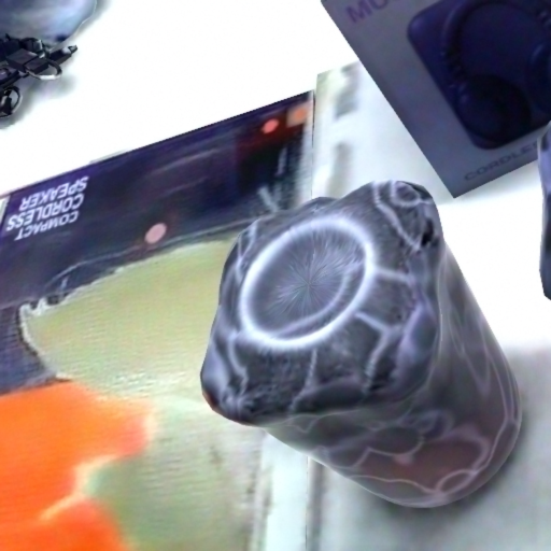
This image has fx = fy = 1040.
**How far is the speaker at 381,320 located from the surface at 173,250? I need it in meters.**
0.256 m.

**How far is the surface at 393,262 located from the surface at 246,286? I need it in meters.**
0.052 m.

**How far is the surface at 128,409 located from the surface at 356,33? I need it in meters.**
0.213 m.

**How far is the surface at 492,341 located from the surface at 407,370? I need it in meters.**
0.077 m.

